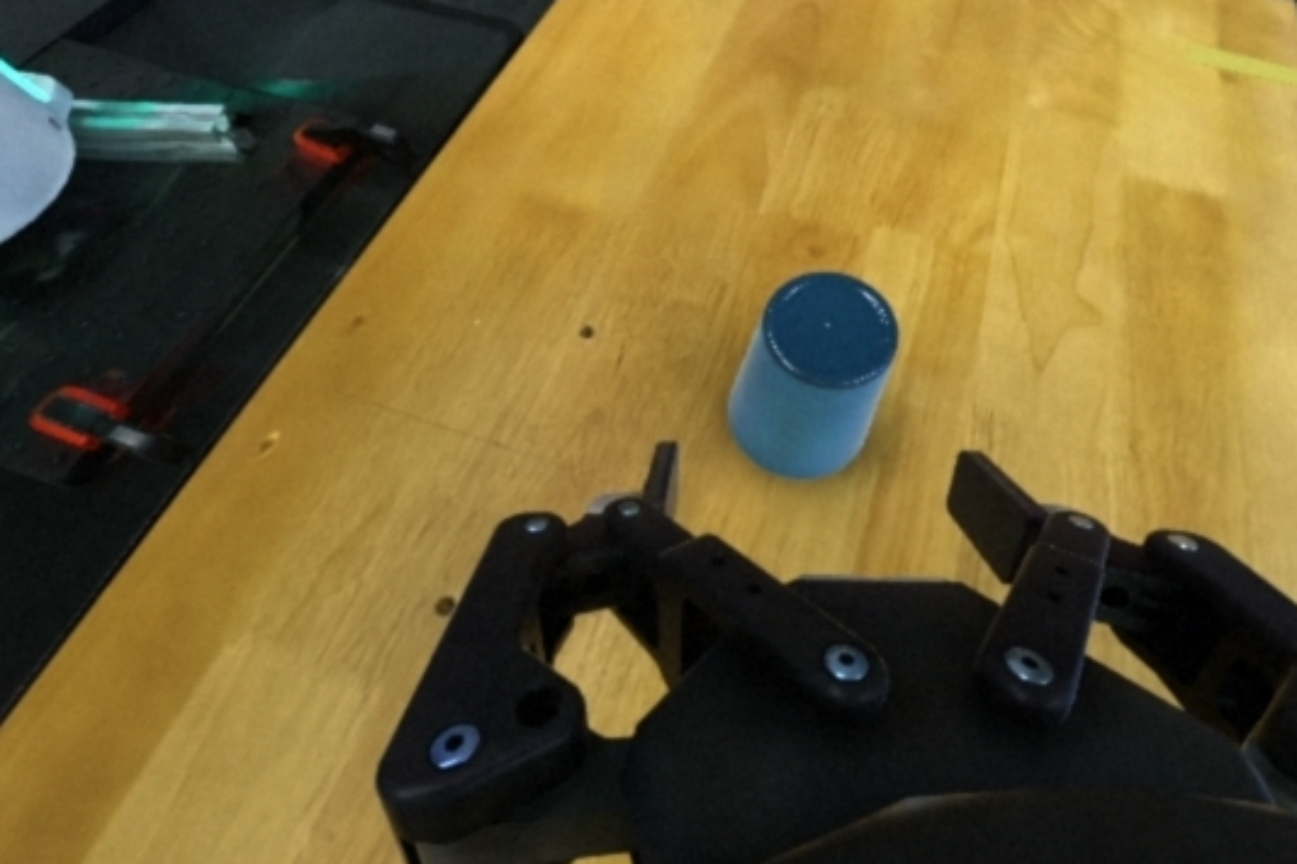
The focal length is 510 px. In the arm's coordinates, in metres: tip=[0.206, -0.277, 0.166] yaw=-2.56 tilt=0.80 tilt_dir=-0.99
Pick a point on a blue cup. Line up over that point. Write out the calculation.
Blue cup: at (850, 354)
Where the gripper would land: (774, 517)
Error right in the picture ≈ 0.021 m
Error up in the picture ≈ 0.046 m
Picture right, in the arm's axes = (cos(yaw), sin(yaw)) = (cos(-2.56), sin(-2.56)) = (-0.836, -0.549)
Picture up, in the arm's axes = (-sin(yaw), cos(yaw)) = (0.549, -0.836)
Move = error right · picture right + error up · picture up = 0.021 · (-0.836, -0.549) + 0.046 · (0.549, -0.836) = (0.008, -0.050) m
New position = tip + move = (0.206, -0.277) + (0.008, -0.050) = (0.214, -0.327) m
Length of the move = √(0.008² + (-0.050)²) = 0.051 m
Lined up to begin with (within 0.02 m)? 0.051 ≥ 0.02, so no
